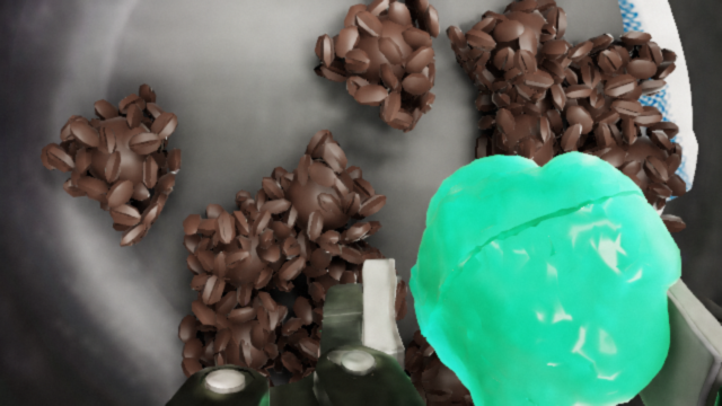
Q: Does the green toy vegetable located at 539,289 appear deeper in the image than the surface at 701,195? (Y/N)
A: N
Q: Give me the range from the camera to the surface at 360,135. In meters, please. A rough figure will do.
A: about 0.27 m
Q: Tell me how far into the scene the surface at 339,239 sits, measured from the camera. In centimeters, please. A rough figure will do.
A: about 25 cm
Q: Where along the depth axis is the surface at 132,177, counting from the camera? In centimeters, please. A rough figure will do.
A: about 24 cm
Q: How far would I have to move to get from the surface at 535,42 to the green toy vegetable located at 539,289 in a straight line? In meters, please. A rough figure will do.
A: about 0.12 m
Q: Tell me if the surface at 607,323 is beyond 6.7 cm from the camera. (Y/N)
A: Y
